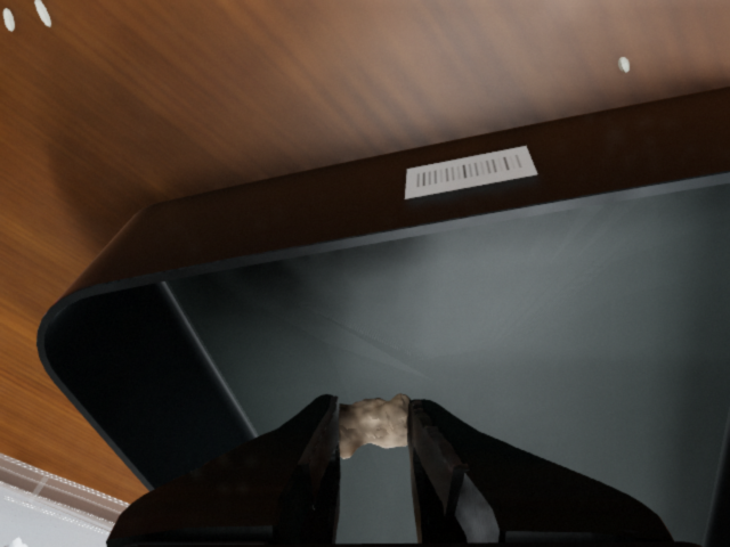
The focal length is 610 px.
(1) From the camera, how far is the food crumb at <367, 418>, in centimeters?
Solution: 14.7 centimetres
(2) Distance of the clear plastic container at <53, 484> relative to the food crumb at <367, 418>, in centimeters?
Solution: 16.1 centimetres
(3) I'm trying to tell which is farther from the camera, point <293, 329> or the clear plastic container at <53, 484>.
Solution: the clear plastic container at <53, 484>
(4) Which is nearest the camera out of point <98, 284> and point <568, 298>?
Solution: point <98, 284>
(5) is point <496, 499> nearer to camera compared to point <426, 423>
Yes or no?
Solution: yes
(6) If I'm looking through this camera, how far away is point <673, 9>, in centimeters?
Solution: 12.7 centimetres
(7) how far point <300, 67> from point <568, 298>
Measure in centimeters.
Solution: 9.8 centimetres
